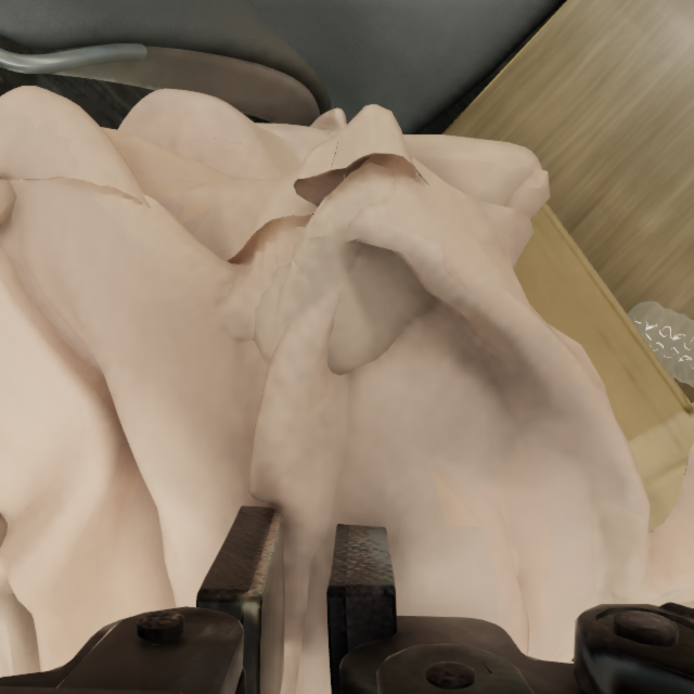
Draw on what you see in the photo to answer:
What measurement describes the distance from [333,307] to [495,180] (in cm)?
2.7

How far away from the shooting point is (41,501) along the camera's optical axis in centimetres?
12.1

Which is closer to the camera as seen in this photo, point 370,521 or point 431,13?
point 370,521

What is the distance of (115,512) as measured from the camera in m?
0.120

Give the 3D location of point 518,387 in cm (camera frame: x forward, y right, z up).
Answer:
(8.7, 2.2, -0.5)

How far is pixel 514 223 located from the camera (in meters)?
0.088

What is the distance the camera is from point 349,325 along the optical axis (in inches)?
3.44

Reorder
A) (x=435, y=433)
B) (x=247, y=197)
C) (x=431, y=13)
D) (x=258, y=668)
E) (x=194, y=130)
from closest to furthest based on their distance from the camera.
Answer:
(x=258, y=668)
(x=435, y=433)
(x=247, y=197)
(x=194, y=130)
(x=431, y=13)

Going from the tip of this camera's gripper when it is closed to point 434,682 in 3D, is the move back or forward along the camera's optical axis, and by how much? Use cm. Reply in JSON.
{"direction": "back", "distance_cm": 5.0}

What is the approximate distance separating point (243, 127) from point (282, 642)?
0.164 m

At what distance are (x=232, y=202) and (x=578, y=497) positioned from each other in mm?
78

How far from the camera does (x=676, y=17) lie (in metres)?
0.648

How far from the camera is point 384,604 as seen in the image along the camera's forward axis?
0.068 metres

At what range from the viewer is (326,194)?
0.088m

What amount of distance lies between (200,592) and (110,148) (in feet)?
0.266

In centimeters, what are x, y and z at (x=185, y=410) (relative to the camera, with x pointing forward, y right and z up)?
(10.7, -2.6, -1.0)

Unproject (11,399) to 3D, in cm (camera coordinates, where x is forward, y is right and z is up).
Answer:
(12.3, -6.2, -1.0)

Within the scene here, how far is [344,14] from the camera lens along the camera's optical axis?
829 millimetres

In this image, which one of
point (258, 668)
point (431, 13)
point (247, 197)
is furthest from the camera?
point (431, 13)

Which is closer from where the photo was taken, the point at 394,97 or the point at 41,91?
the point at 41,91

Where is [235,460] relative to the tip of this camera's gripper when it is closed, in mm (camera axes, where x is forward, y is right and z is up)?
(1, -13, 17)

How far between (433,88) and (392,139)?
2.609 ft

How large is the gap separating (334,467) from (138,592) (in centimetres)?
5.6

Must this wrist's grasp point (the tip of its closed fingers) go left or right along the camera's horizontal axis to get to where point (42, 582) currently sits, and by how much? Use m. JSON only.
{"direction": "left", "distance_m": 0.047}

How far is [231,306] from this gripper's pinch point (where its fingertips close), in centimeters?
4.3

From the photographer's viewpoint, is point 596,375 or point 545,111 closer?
point 596,375

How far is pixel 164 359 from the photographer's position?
0.107 metres
